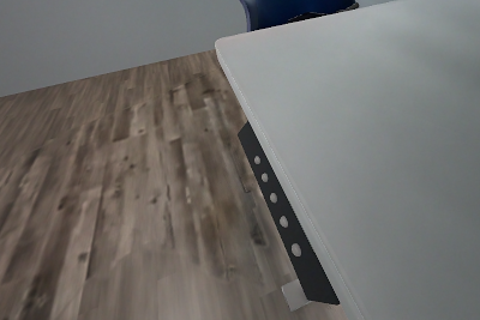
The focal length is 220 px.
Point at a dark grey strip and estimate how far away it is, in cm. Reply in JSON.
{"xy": [309, 276], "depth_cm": 12.0}
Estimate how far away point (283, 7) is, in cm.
85.4
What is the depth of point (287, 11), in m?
0.86
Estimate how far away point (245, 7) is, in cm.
68.1
